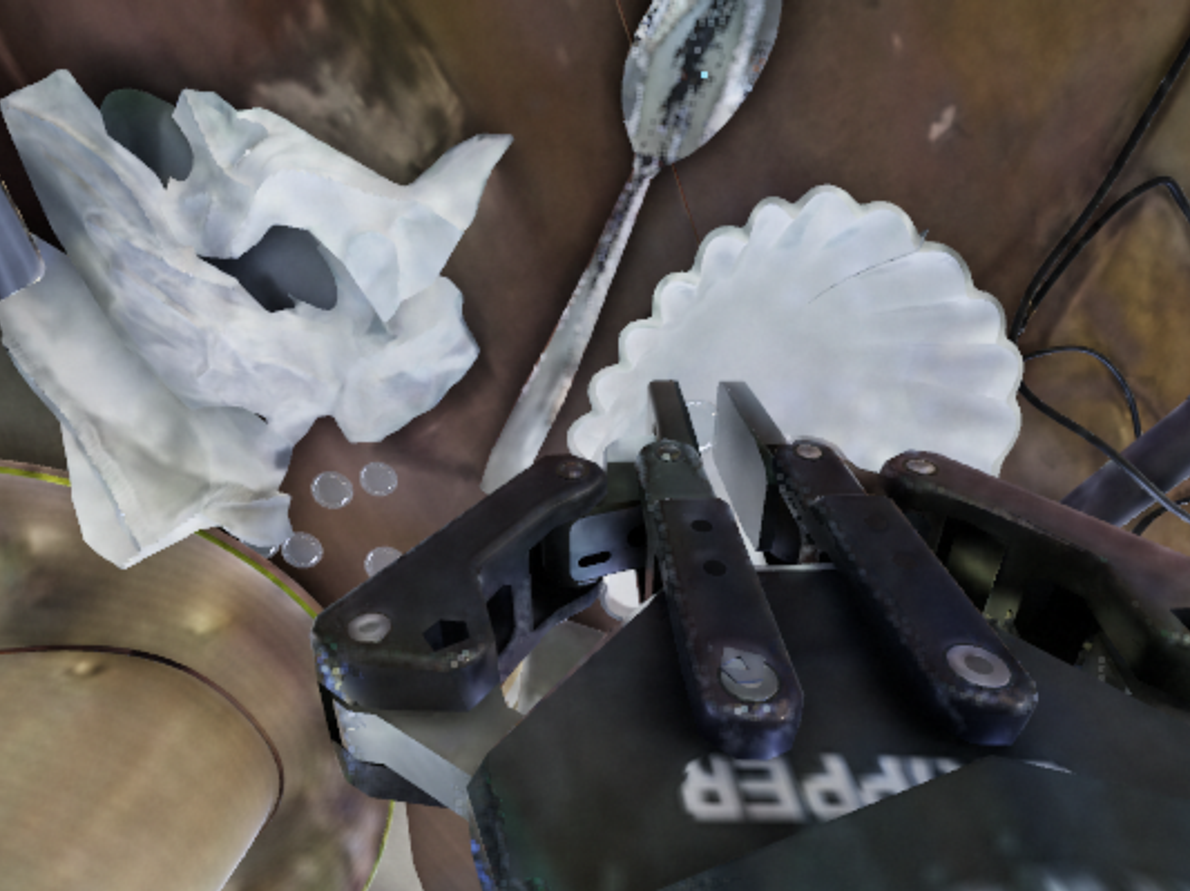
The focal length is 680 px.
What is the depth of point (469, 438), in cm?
28.2
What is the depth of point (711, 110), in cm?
22.0
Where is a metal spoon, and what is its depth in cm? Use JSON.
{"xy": [666, 65], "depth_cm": 21.6}
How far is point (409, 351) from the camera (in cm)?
23.8
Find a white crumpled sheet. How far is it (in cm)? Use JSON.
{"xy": [186, 449], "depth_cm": 26.7}
